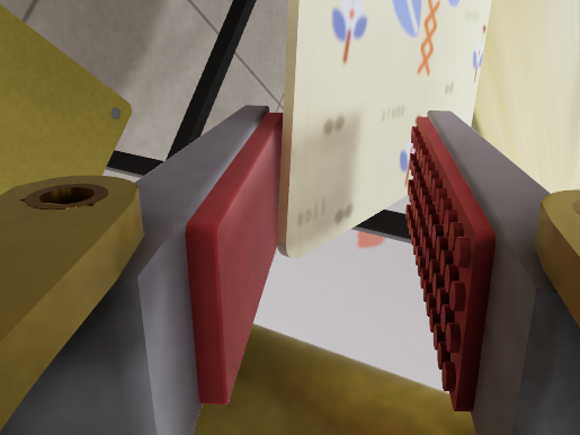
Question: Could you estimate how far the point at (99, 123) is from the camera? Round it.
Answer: 61 centimeters

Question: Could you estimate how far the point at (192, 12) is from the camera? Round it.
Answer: 108 centimeters

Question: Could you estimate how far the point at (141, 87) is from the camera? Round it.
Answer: 102 centimeters

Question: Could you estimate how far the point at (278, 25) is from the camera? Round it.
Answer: 130 centimeters

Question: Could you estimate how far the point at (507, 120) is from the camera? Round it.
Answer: 22 centimeters

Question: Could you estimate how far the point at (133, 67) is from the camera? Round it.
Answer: 100 centimeters

